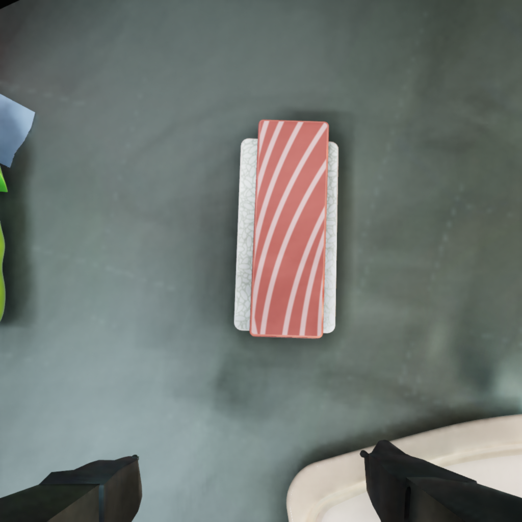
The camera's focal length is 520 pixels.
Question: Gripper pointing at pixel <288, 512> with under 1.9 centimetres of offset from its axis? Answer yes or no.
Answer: no

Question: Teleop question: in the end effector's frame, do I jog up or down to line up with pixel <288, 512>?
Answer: down

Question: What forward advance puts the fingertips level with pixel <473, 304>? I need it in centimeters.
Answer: 6.7

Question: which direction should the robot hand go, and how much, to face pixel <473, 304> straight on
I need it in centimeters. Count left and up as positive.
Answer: (-8.7, 2.6)

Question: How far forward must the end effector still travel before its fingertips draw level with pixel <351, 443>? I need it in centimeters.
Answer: 4.9

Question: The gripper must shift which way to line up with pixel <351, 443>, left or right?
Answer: right

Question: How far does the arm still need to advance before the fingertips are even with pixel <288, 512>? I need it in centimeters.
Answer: 3.2

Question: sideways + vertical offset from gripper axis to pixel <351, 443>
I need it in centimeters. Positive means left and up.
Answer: (-3.8, -2.5)

